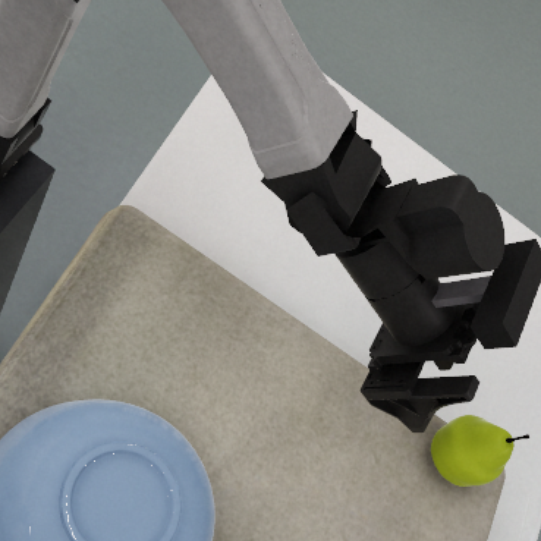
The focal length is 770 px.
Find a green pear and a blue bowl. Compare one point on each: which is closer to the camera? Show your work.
Green pear: pixel (483, 456), depth ≈ 73.0 cm
Blue bowl: pixel (91, 483), depth ≈ 56.1 cm
Depths: 56.1 < 73.0
Closer: blue bowl
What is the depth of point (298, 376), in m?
0.755
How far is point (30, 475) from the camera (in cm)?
55.5
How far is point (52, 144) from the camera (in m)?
1.686
